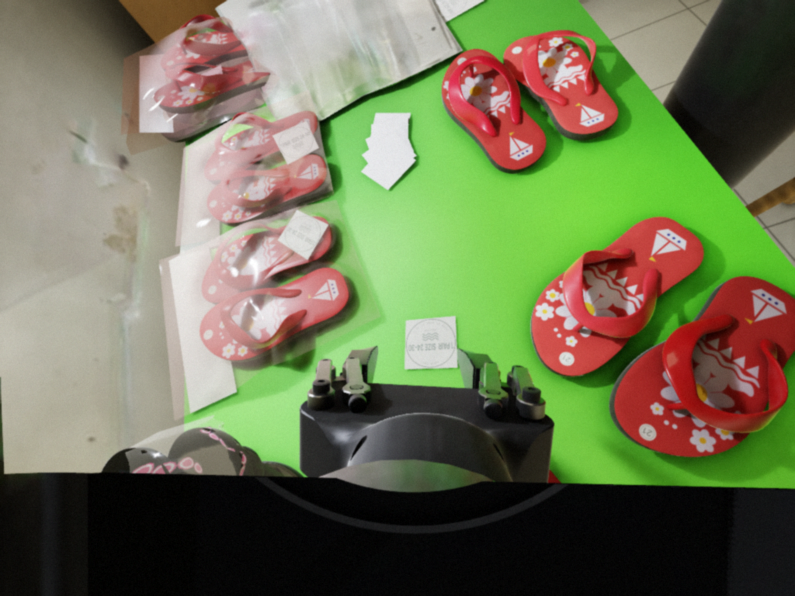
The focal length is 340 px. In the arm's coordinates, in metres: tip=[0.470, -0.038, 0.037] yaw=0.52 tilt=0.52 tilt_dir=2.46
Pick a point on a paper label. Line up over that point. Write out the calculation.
Paper label: pixel (440, 337)
Going straight down, the gripper lands at: (432, 368)
Gap right in the picture ≈ 0.008 m
Gap up in the picture ≈ 0.028 m
Picture right, in the arm's axes = (cos(yaw), sin(yaw)) = (cos(0.52), sin(0.52)) = (0.868, 0.497)
Picture up, in the arm's axes = (-sin(yaw), cos(yaw)) = (-0.497, 0.868)
Move = gap right * picture right + gap up * picture up = 0.008 * (0.868, 0.497) + 0.028 * (-0.497, 0.868) = (-0.007, 0.028) m
New position = tip + move = (0.470, -0.038) + (-0.007, 0.028) = (0.463, -0.010) m
Distance to move = sqrt((-0.007)^2 + 0.028^2) = 0.029 m
Already lined up (within 0.02 m)? 0.029 >= 0.02, so no
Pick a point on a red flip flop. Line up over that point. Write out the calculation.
Red flip flop: pixel (665, 398)
Going straight down, the gripper lands at: (432, 368)
Gap right in the picture ≈ 0.174 m
Gap up in the picture ≈ -0.025 m
Picture right, in the arm's axes = (cos(yaw), sin(yaw)) = (cos(0.52), sin(0.52)) = (0.868, 0.497)
Picture up, in the arm's axes = (-sin(yaw), cos(yaw)) = (-0.497, 0.868)
Move = gap right * picture right + gap up * picture up = 0.174 * (0.868, 0.497) + (-0.025) * (-0.497, 0.868) = (0.163, 0.065) m
New position = tip + move = (0.470, -0.038) + (0.163, 0.065) = (0.633, 0.027) m
Distance to move = sqrt(0.163^2 + 0.065^2) = 0.175 m
Already lined up (within 0.02 m)? 0.175 >= 0.02, so no
